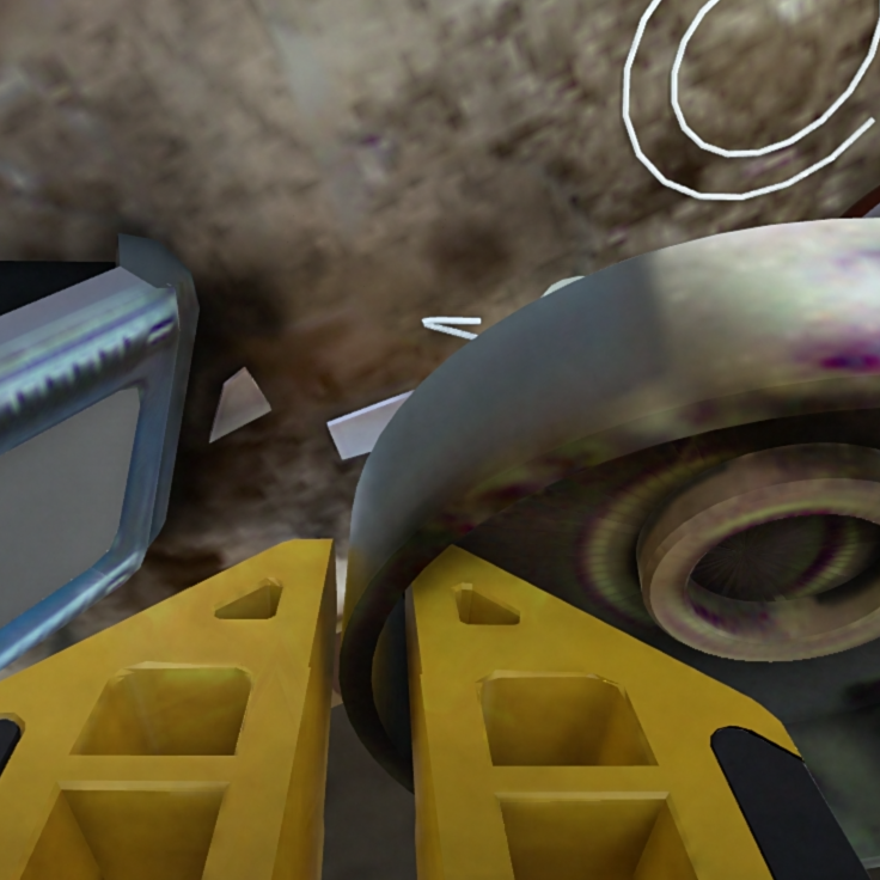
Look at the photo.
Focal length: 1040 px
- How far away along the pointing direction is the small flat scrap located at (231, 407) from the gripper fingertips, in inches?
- 4.9 inches.
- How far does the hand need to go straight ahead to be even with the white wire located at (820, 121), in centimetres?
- 16.3 centimetres.
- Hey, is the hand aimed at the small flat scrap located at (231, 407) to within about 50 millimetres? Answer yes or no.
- No.
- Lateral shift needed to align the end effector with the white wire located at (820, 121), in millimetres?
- Right: 105 millimetres.
